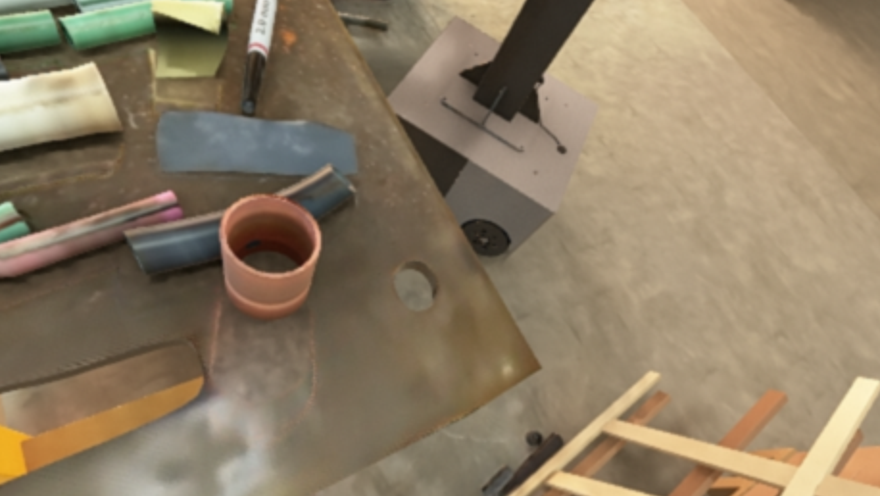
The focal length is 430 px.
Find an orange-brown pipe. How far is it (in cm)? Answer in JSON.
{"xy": [244, 218], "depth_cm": 23.0}
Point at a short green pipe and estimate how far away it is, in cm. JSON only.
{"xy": [112, 31], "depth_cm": 29.4}
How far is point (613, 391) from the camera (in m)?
1.239
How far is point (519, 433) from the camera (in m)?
1.117
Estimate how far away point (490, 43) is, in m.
1.266
